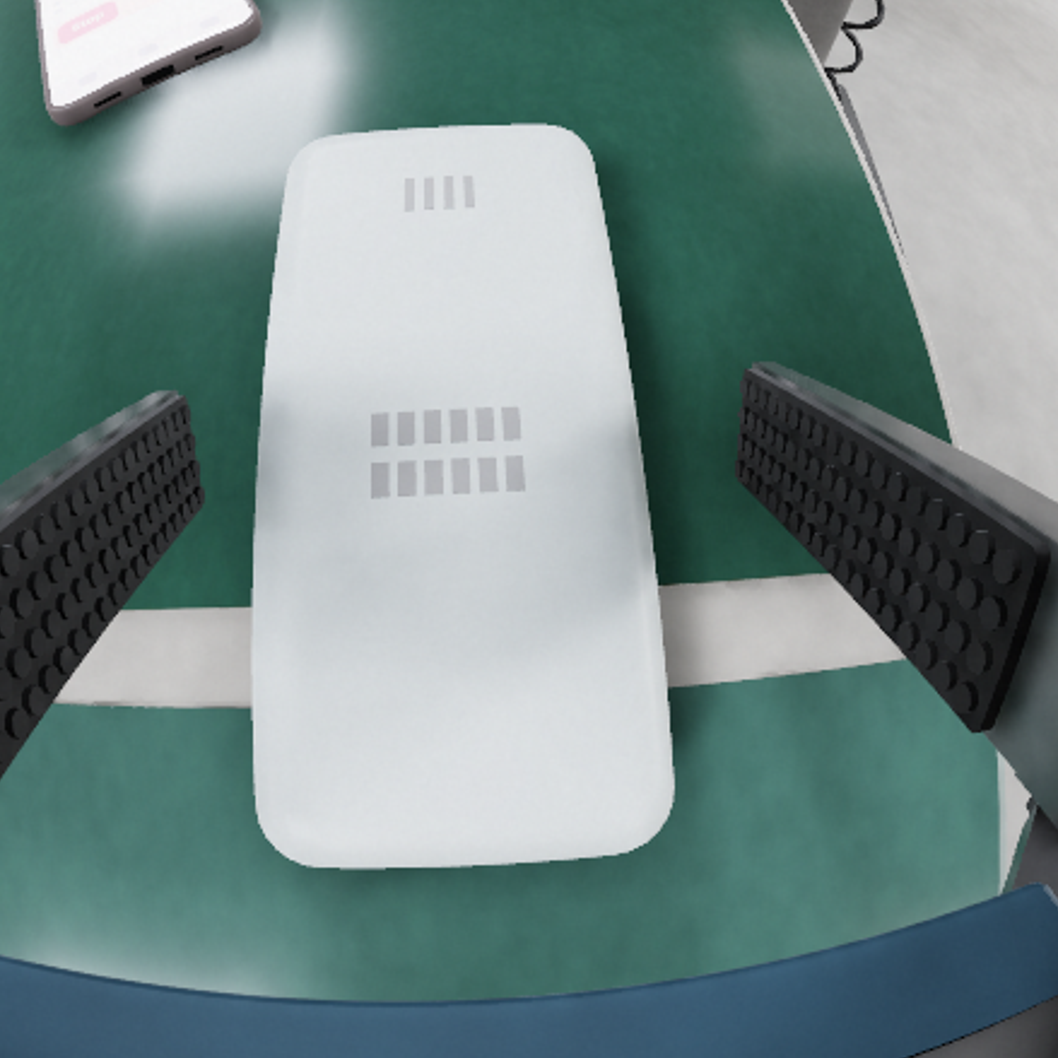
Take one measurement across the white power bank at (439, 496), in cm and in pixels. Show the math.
Real size ≈ 6.6 cm
Endpoints: (255, 509), (645, 483)
Size in pixels = √((645 − 255)² + (509 − 483)²) = 391 px
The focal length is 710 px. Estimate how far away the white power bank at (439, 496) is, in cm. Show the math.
Depth = focal length × real size ÷ size in pixels = 710 × 6.6 ÷ 391 = 12.0 cm
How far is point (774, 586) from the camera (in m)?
0.14
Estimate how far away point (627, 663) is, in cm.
10.8
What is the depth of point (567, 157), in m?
0.14
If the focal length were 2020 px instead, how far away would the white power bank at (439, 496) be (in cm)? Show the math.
Depth = focal length × real size ÷ size in pixels = 2020 × 6.6 ÷ 391 = 34.1 cm
